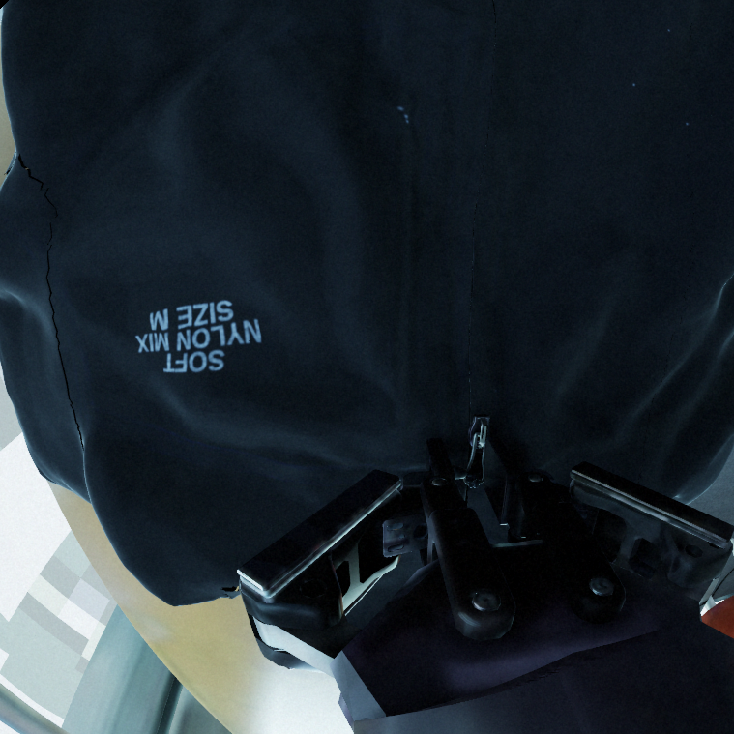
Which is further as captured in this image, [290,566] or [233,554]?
[233,554]

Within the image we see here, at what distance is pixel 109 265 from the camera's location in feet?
0.467

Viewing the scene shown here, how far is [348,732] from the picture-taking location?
387 millimetres

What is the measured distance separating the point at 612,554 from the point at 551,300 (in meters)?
0.101

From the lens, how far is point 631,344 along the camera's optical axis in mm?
144

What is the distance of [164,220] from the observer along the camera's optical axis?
0.427ft

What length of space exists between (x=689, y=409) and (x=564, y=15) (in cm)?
19.3

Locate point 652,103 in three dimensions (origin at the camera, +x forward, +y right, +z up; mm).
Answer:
(111, 117, 119)

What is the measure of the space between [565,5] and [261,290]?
0.174 metres

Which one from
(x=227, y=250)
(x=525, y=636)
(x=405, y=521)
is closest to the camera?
(x=525, y=636)

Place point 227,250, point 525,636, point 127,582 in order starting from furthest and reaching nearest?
point 127,582 → point 227,250 → point 525,636

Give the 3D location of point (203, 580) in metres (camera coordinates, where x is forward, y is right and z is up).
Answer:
(0.158, -0.081, -0.099)

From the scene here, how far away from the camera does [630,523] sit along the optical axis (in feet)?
0.300

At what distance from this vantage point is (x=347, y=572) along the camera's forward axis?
0.097 metres

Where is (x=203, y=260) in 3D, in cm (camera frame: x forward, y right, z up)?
(14.1, -6.4, 4.2)

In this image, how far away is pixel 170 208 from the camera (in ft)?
0.419

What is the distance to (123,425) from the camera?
0.521 ft

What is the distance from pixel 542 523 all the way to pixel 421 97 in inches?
5.76

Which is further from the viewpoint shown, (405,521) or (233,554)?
(233,554)

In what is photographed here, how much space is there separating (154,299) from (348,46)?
12.7 centimetres

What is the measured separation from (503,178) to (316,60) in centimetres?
8.4

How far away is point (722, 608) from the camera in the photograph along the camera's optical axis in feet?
2.770

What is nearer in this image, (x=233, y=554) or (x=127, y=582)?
(x=233, y=554)
